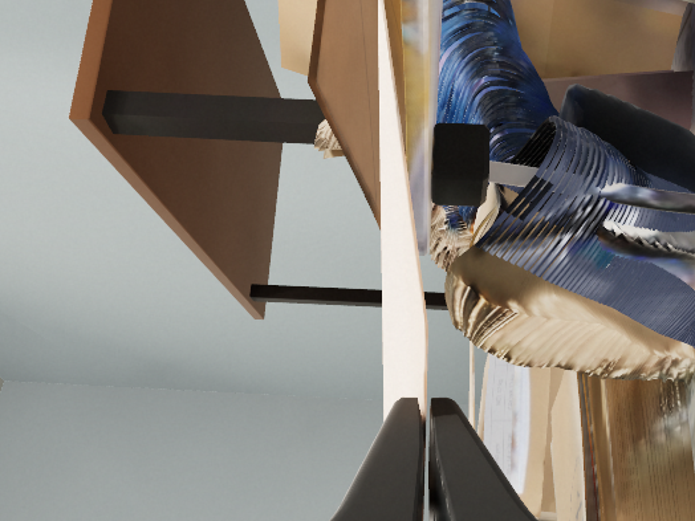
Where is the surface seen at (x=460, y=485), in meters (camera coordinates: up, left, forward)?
(-0.022, -0.011, 0.084)

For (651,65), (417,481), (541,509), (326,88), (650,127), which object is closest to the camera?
(417,481)

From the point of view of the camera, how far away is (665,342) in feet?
2.373

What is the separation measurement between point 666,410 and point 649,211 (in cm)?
23.0

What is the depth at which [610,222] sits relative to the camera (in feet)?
2.032

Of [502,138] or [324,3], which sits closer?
[324,3]

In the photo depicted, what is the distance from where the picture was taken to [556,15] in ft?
2.904

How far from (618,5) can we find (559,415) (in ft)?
1.616

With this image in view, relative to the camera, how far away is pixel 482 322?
623 mm

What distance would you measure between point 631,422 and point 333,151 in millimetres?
397

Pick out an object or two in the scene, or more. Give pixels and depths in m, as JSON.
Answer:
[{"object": "light brown cardboard", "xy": [414, 379], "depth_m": 0.115}]

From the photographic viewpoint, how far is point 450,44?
740mm

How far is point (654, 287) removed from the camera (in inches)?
26.33

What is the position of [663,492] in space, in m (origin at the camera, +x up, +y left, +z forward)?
(-0.200, -0.272, 0.721)

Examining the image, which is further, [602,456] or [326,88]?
[602,456]

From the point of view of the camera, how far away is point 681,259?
64.5 cm

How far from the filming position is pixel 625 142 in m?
0.677

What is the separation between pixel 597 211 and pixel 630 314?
0.120m
